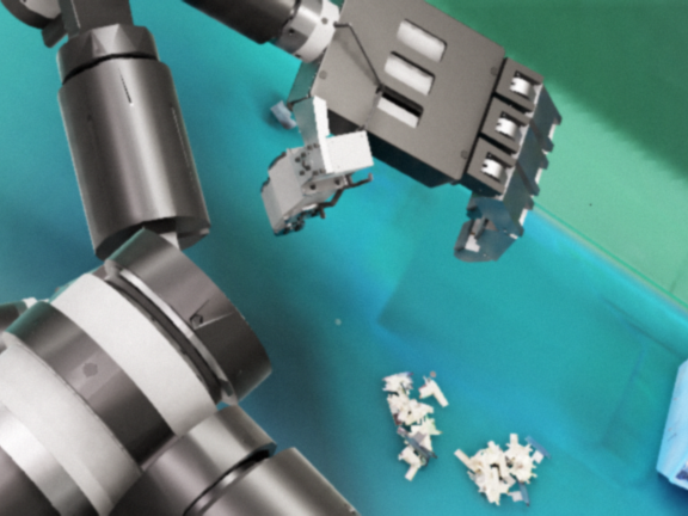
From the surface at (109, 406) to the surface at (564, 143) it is 103cm.
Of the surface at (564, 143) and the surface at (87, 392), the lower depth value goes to the surface at (87, 392).
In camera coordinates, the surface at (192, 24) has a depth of 204cm.
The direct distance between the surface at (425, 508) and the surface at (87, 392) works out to 78cm.
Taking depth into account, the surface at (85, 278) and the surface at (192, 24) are 84cm apart.
